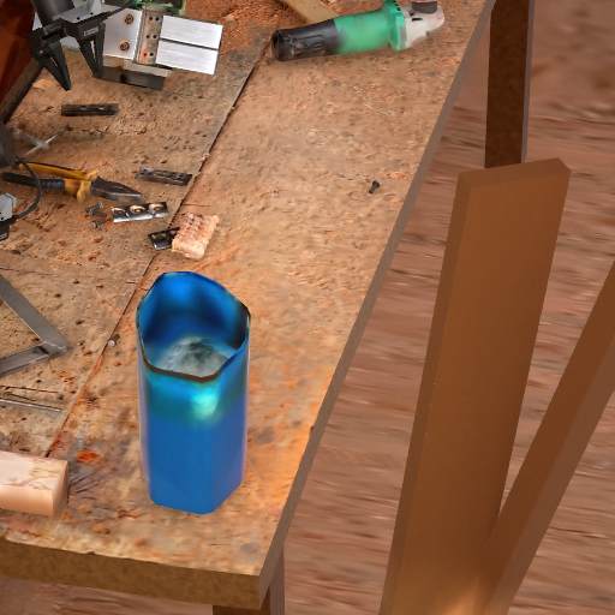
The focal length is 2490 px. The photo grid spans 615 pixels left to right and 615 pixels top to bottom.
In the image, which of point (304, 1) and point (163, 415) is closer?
point (163, 415)

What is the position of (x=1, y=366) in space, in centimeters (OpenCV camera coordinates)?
(-42.4, 8.2, 345.1)

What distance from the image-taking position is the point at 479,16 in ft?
14.117

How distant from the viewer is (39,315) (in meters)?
3.561

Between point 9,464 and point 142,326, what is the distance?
0.251 m

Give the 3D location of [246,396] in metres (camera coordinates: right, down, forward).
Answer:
(-0.078, 0.115, 3.188)

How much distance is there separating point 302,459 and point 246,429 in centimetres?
9.7

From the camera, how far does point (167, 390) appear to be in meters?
3.087

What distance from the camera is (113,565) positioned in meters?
3.143

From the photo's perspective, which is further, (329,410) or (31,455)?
(329,410)

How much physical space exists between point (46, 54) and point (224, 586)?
101.4 cm

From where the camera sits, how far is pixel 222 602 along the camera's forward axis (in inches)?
123.66

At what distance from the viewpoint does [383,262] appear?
146.21 inches

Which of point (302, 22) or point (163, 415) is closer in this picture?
point (163, 415)

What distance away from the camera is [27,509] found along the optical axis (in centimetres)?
320.4

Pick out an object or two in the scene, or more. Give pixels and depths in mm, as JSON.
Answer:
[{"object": "blue container", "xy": [178, 351], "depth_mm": 3203}, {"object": "rectangular metal plate", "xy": [147, 172], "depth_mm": 3878}, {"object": "metal square ruler", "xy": [15, 303], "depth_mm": 3586}, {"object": "yellow black pliers", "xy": [94, 184], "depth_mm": 3819}, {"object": "green angle grinder", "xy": [400, 29], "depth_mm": 4148}, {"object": "bumpy rectangular block", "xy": [201, 227], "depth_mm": 3705}]

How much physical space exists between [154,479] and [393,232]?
740 mm

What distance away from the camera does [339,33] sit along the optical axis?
4145 millimetres
